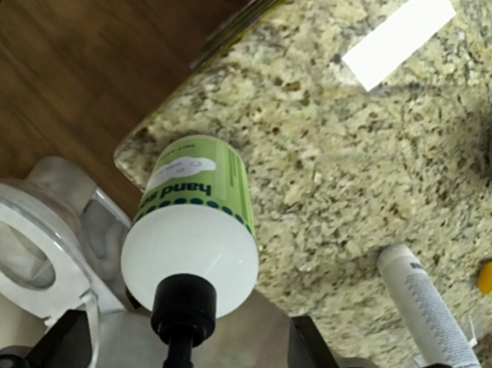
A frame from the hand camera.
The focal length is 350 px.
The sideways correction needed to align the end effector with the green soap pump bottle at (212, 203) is 0.8 cm right.
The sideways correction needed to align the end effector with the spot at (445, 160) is 21.1 cm right.
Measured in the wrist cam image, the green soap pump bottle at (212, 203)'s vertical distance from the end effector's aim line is 4.2 cm up.
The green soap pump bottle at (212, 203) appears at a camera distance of 16.1 cm.
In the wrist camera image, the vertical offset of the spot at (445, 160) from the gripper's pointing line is 5.6 cm up.
